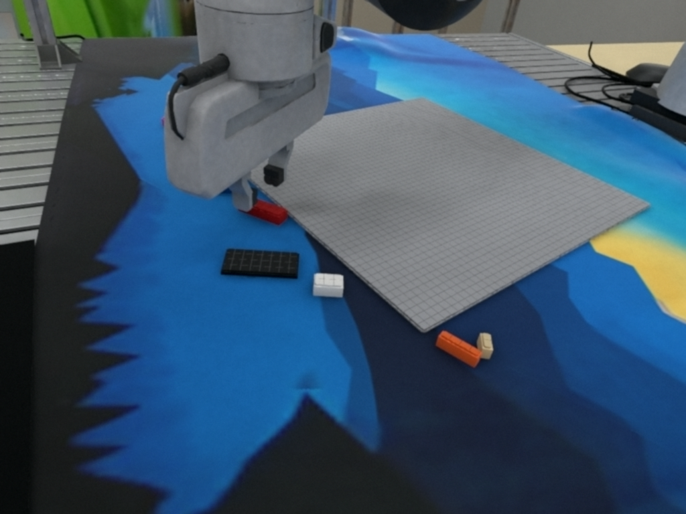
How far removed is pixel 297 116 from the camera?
444 millimetres

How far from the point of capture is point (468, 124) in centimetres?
72.0

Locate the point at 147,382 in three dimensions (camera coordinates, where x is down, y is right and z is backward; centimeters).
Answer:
(8.1, -12.6, -31.2)

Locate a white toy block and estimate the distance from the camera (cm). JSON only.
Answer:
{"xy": [329, 283], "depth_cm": 38.9}

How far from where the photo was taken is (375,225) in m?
0.48

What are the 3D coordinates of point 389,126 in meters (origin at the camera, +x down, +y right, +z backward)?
(-0.183, 0.066, -0.682)

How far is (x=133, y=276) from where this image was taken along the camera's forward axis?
391 mm

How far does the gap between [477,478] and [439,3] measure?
0.933 feet

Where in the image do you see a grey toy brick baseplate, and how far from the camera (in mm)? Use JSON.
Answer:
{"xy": [433, 249], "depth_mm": 454}

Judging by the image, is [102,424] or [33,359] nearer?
[102,424]

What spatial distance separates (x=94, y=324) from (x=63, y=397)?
6.2 centimetres

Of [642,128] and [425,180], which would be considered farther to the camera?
[642,128]

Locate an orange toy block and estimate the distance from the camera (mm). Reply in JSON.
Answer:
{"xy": [445, 341], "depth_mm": 354}

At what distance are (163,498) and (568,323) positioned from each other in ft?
1.05

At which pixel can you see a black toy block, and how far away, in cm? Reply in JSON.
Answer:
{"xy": [242, 260], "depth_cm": 41.1}

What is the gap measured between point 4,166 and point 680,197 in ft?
2.52

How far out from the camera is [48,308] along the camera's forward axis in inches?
13.97

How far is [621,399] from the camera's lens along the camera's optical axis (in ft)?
1.11

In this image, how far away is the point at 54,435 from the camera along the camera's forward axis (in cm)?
27.8

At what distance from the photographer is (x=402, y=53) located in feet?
3.33

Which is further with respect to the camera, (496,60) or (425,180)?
(496,60)
